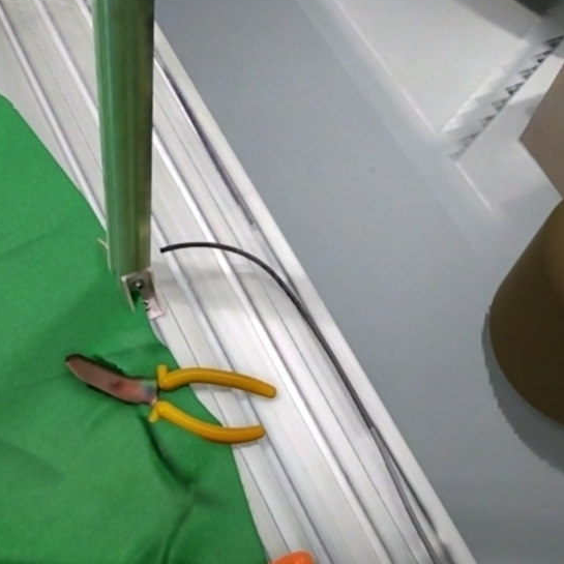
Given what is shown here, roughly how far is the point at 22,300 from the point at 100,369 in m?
0.104

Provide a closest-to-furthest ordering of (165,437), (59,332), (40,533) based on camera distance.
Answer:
(40,533), (165,437), (59,332)

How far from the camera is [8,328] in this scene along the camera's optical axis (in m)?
0.736

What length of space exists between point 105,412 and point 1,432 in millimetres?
82

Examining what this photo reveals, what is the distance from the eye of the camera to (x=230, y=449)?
707mm

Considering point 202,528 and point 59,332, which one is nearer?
point 202,528

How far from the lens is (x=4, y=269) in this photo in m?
0.764

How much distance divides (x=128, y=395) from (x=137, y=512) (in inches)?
3.72

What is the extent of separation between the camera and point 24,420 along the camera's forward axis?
0.698 metres

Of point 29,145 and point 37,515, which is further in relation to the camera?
point 29,145

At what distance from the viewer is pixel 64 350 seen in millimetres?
733

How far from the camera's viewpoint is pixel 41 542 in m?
0.646

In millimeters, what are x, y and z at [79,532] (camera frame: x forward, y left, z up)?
(656, 155, -191)

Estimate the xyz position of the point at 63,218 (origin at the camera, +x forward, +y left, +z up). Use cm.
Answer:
(79.8, 20.6, 6.0)

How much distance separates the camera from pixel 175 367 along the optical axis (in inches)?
28.94

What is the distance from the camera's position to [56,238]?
0.786 m

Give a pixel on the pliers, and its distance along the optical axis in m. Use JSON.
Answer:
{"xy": [132, 393], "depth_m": 0.709}

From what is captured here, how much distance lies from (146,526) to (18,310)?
0.221m
